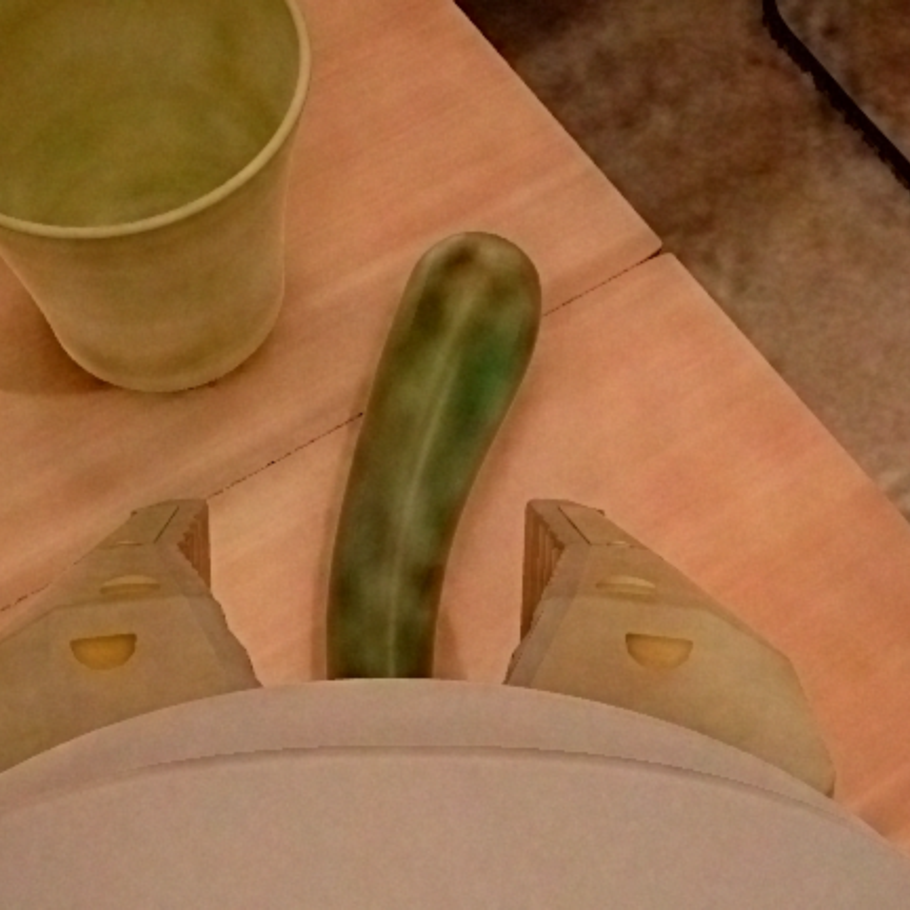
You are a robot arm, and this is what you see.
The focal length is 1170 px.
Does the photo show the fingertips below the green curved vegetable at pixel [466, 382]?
Yes.

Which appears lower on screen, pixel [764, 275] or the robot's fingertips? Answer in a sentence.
The robot's fingertips are lower in the image.

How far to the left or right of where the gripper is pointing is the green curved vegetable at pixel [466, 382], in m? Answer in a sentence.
The side offset from the fingertips to the green curved vegetable at pixel [466, 382] works out to 0.023 metres to the right.

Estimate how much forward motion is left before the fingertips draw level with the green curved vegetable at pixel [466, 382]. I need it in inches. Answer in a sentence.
Along the tool axis, the green curved vegetable at pixel [466, 382] sits beyond the tool tip by 2.1 inches.

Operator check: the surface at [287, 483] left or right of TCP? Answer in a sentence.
The surface at [287, 483] lies to the gripper's left.

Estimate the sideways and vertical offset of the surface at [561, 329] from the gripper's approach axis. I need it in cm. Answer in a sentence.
Aligning the claw with the surface at [561, 329] in gripper coordinates takes 5.1 centimetres to the right and 2.8 centimetres up.

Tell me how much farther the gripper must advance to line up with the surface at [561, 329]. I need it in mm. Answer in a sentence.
For the fingertips to be even with the surface at [561, 329], the arm must advance 98 millimetres.

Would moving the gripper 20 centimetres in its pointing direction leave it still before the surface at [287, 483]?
no

